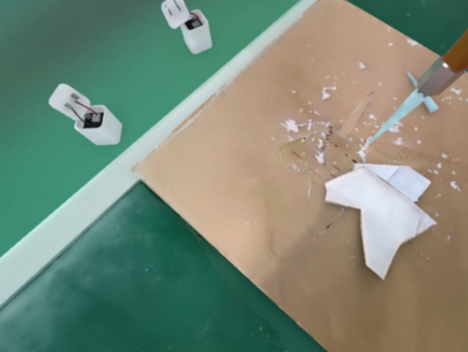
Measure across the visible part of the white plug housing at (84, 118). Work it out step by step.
Physical span ≈ 3.4 cm
Opposite edges: (76, 130), (94, 105)
Apparent span = √((94 − 76)² + (130 − 105)²) = 31 px
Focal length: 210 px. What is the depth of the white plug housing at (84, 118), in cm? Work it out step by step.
Depth = focal length × physical span / apparent span = 210 × 3.4 / 31 = 23.0 cm
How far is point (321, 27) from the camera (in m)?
0.29
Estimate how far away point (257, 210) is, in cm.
22.5
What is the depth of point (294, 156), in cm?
24.1
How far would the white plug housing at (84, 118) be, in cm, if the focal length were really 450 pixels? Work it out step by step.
Depth = focal length × physical span / apparent span = 450 × 3.4 / 31 = 49.4 cm
